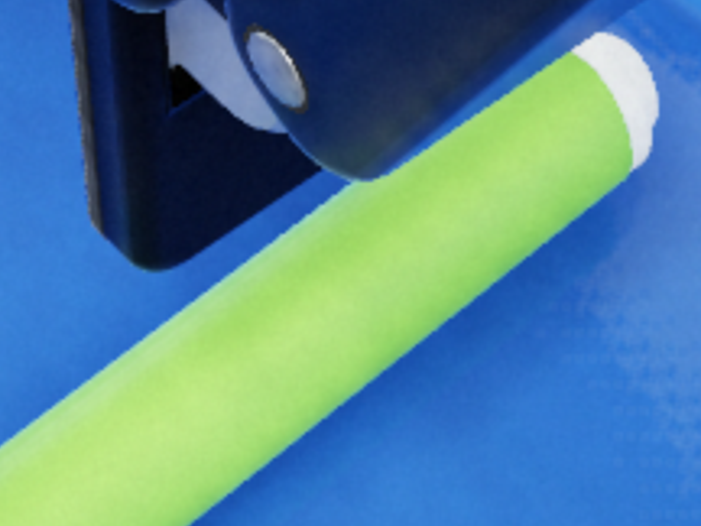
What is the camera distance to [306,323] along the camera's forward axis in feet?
0.898

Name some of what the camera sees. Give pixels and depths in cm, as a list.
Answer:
- green pen (154, 478): 26.7 cm

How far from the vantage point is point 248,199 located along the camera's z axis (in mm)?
227

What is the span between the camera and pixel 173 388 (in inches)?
10.57

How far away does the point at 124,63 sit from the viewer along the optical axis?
0.204 m

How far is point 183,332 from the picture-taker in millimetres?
272

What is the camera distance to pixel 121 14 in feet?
0.654

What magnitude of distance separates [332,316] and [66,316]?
0.029 meters

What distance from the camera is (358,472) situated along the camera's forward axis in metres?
0.282

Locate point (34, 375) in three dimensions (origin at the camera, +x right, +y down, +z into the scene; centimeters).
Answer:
(-2.9, 1.0, 28.7)

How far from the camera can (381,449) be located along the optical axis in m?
0.284

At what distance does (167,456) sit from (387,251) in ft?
0.092

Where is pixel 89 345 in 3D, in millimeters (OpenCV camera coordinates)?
(-24, 8, 289)
